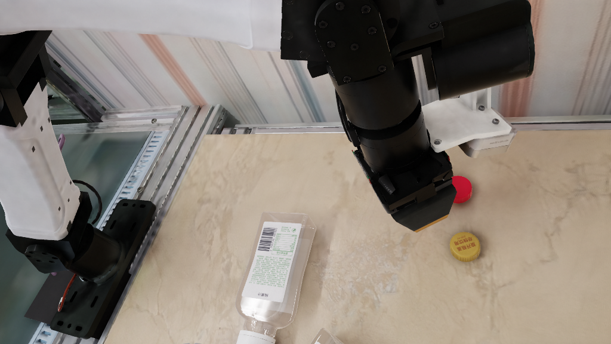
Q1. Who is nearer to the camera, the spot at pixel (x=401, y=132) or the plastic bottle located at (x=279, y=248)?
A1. The spot at pixel (x=401, y=132)

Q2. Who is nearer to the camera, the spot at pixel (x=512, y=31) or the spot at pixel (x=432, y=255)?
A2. The spot at pixel (x=512, y=31)

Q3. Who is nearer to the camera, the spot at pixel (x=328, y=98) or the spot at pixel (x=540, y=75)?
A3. The spot at pixel (x=540, y=75)

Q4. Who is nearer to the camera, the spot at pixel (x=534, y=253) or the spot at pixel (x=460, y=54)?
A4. The spot at pixel (x=460, y=54)

